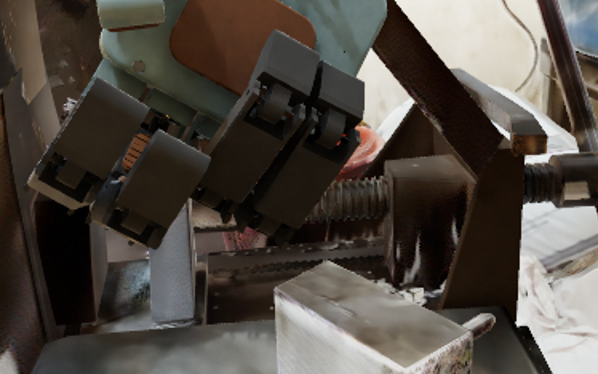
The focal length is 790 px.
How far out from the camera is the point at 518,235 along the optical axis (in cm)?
55.1

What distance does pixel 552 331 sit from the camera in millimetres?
1493

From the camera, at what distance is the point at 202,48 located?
0.331m

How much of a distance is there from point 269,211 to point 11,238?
26.6cm

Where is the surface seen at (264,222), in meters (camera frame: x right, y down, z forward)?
(-0.013, 0.014, 0.311)

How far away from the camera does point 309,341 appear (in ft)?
1.267

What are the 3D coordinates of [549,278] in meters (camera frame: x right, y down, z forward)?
(0.495, 0.180, 1.582)

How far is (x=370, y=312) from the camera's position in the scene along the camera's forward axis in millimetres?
375

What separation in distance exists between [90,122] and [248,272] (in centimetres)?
41.8

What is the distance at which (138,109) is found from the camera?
0.251 m

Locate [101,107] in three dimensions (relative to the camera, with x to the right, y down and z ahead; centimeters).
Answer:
(-6.2, -2.5, 24.8)

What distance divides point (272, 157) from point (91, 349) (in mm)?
295

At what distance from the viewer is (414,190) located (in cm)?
59.9

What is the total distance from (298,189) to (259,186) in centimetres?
1.8

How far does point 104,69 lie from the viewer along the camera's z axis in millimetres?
330

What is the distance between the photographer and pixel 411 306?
1.244 feet
